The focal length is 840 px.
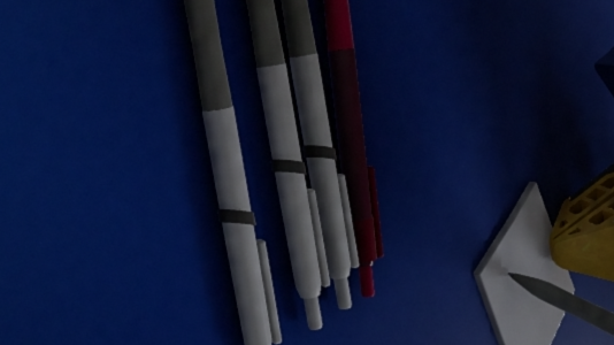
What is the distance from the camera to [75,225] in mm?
232

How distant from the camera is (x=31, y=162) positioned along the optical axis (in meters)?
0.22

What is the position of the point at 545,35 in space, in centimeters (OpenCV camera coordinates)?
(13.1, -7.6, 46.7)

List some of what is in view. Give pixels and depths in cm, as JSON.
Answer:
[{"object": "white pen", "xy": [334, 201], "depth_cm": 30.6}, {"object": "red pen", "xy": [351, 162], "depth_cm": 31.7}]

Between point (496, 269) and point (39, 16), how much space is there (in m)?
0.27

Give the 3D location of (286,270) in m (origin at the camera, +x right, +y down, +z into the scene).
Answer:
(-0.007, 0.035, 0.301)

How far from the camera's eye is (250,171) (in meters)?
0.29

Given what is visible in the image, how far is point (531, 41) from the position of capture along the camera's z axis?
0.45 meters

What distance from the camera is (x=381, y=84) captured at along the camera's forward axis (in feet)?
1.14

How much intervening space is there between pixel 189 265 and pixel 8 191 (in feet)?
0.22

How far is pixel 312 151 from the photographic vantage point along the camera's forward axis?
0.30 metres

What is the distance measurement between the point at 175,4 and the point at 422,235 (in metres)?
0.16

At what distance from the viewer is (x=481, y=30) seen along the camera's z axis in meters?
0.41

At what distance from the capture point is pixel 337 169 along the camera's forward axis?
0.32 m

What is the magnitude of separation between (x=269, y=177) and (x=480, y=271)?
0.492 feet
